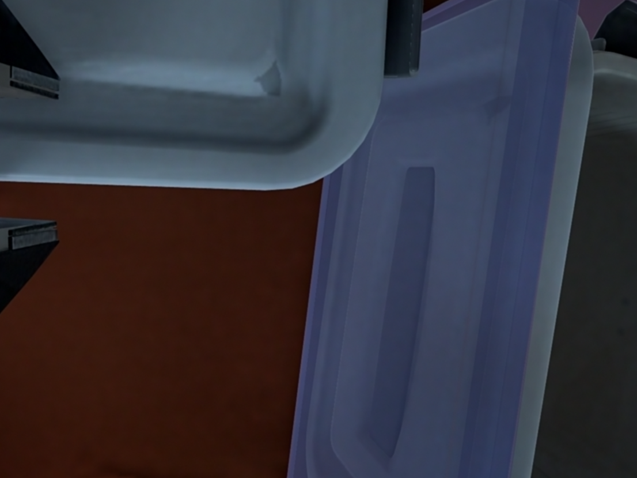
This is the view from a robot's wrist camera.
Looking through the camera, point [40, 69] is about 145 millimetres away.
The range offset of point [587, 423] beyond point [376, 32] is 177 millimetres.
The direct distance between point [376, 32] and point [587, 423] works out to 291 millimetres.
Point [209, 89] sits 187 millimetres from the camera.
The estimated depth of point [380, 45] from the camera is 202 millimetres.
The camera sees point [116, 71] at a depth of 174 millimetres.
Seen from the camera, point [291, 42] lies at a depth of 197 millimetres.
